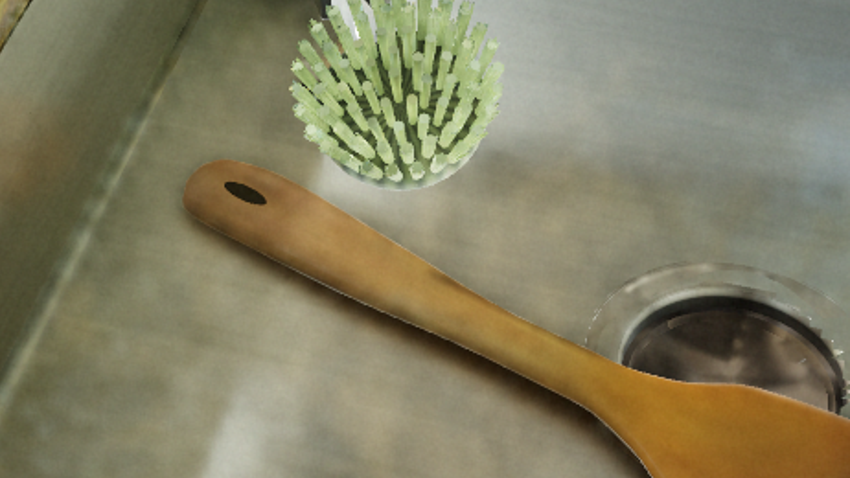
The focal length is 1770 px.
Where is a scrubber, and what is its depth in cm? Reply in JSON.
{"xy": [365, 100], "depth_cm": 57.1}
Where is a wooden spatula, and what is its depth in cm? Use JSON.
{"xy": [243, 208], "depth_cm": 75.1}
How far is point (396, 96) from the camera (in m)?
0.565
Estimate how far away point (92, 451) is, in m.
0.673
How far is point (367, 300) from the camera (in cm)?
71.6
